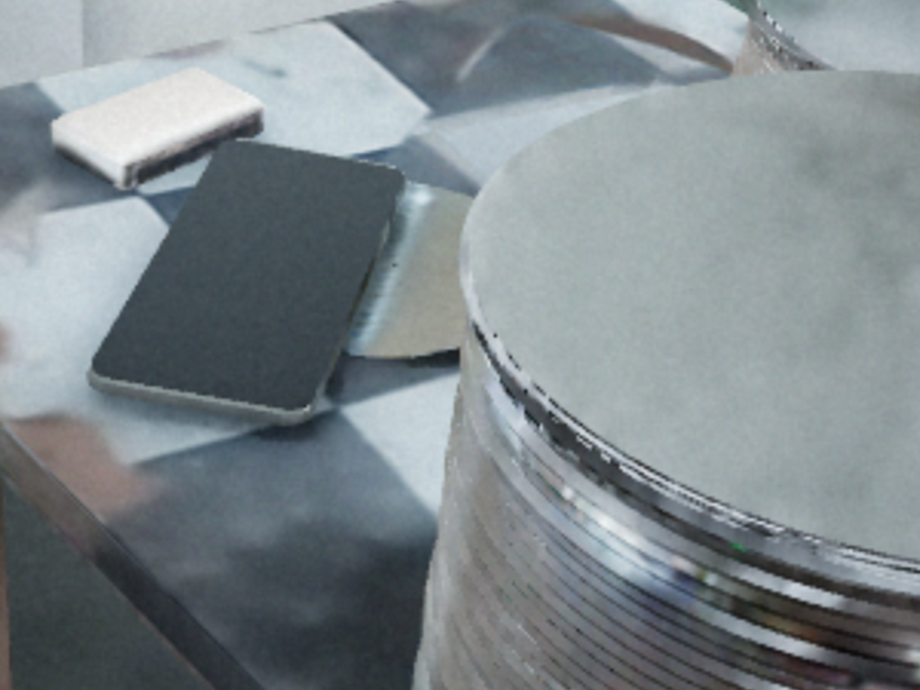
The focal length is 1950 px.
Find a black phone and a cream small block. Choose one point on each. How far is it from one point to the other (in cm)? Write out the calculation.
Black phone: pixel (216, 292), depth: about 67.4 cm
Cream small block: pixel (130, 157), depth: about 73.4 cm
Difference in the image plane: about 7.2 cm
Depth difference = 73.4 - 67.4 = 6.0 cm
Total distance = sqrt(difference in the image plane^2 + depth difference^2) = sqrt(7.2^2 + 6.0^2) = 9.4 cm
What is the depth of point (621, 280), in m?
0.467
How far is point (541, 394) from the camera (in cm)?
41.9
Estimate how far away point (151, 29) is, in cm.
215.1
